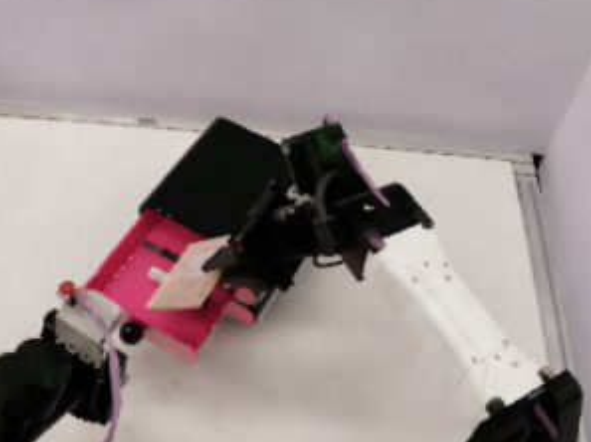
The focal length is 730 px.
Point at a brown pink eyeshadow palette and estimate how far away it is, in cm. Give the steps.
Position in the image: (184, 275)
Endpoints: (169, 310), (222, 237)
Apparent size = √((222 - 169)² + (310 - 237)²) = 90 px
Real size ≈ 10.9 cm
Depth = focal length · real size / apparent size = 730 · 10.9 / 90 = 88.4 cm
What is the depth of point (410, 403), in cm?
102.2
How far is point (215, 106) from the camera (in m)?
1.273
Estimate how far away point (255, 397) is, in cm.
98.5
